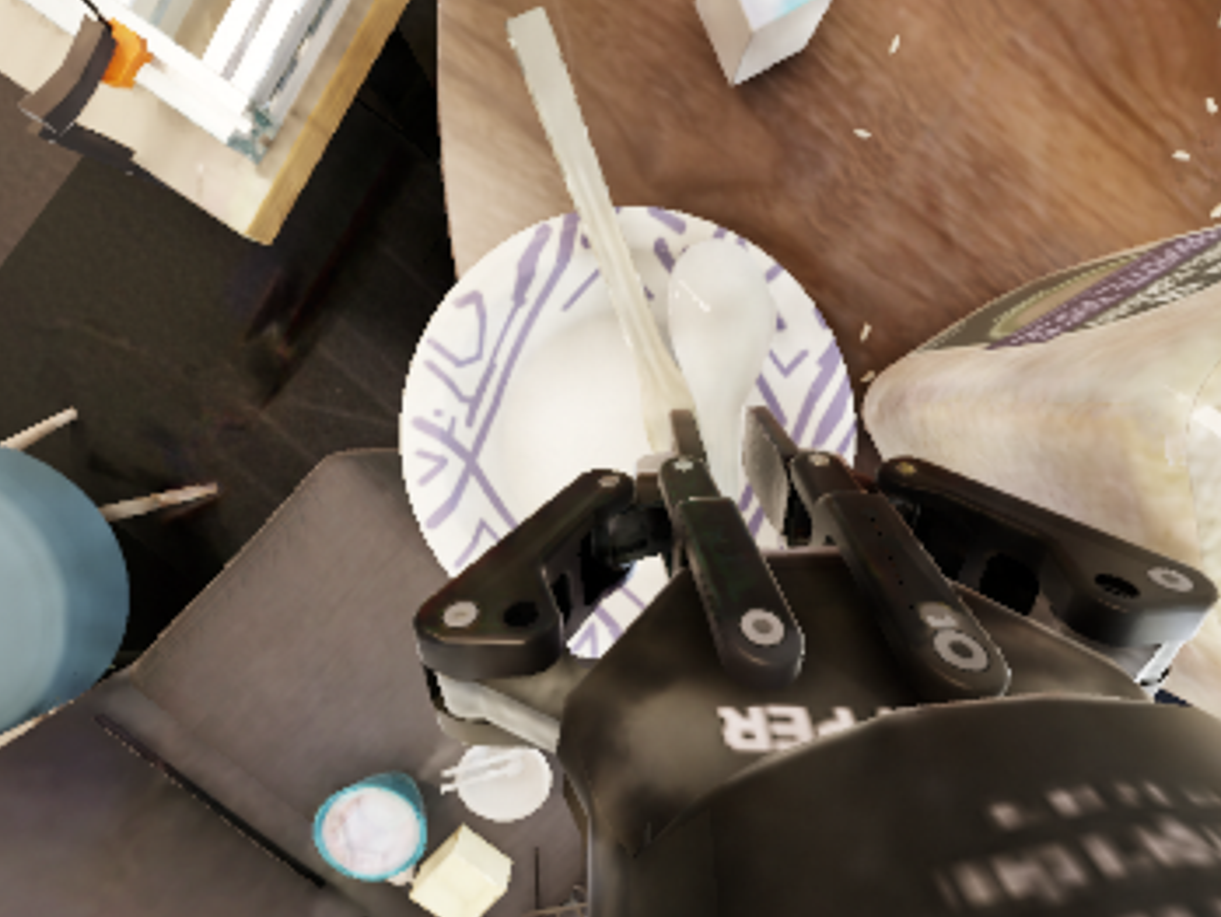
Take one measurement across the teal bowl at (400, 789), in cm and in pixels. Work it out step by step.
Physical size: about 20.0 cm
Opposite edges: (322, 856), (423, 805)
Size in pixels = sqrt((423 - 322)^2 + (856 - 805)^2) = 113 px
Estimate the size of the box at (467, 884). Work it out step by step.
Physical size: about 14.2 cm
Opposite edges: (434, 854), (489, 904)
Size in pixels = sqrt((489 - 434)^2 + (904 - 854)^2) = 74 px
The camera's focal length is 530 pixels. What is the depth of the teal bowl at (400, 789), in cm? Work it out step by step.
Distance from the camera = focal length * physical size / size in pixels = 530 * 20.0 / 113 = 93.8 cm
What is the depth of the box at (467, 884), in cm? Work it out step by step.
Distance from the camera = focal length * physical size / size in pixels = 530 * 14.2 / 74 = 101.7 cm
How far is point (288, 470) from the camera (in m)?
1.260
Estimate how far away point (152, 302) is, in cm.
118.5
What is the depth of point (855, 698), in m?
0.071
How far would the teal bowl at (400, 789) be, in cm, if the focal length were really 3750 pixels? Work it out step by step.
Distance from the camera = focal length * physical size / size in pixels = 3750 * 20.0 / 113 = 663.7 cm
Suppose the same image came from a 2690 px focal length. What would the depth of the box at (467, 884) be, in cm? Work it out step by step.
Distance from the camera = focal length * physical size / size in pixels = 2690 * 14.2 / 74 = 516.2 cm
